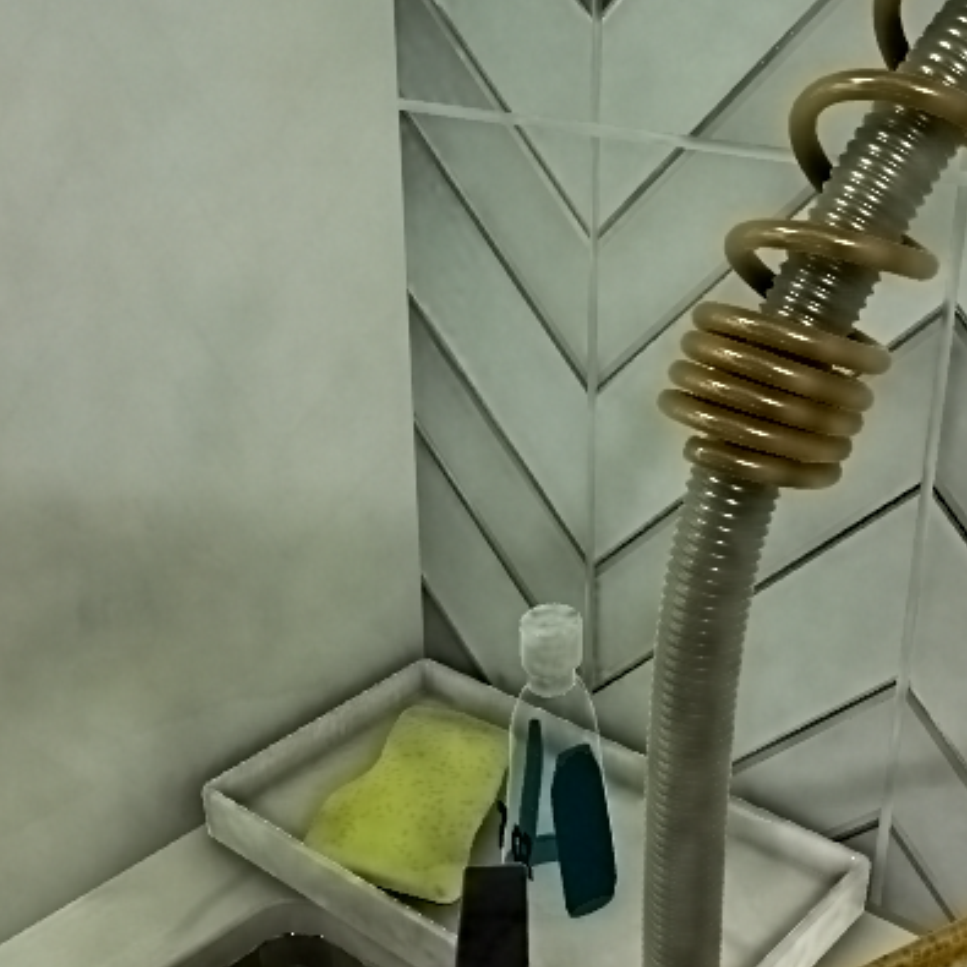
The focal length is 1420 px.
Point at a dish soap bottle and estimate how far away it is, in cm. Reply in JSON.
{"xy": [559, 806], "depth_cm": 55.1}
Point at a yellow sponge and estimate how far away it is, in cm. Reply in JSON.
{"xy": [361, 828], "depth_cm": 59.1}
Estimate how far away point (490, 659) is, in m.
0.695
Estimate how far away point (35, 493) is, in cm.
52.7
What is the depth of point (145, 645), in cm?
58.7
